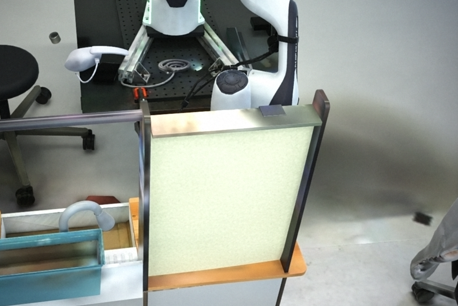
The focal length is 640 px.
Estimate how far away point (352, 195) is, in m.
2.506
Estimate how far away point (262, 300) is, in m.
1.579
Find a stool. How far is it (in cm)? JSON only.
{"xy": [5, 70], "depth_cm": 229.5}
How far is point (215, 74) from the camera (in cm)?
181.4
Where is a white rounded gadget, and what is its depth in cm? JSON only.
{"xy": [75, 63], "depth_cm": 178.0}
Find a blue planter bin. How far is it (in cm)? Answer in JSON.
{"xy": [64, 263], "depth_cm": 137.1}
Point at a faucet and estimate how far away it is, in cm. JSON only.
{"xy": [102, 220], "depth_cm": 139.4}
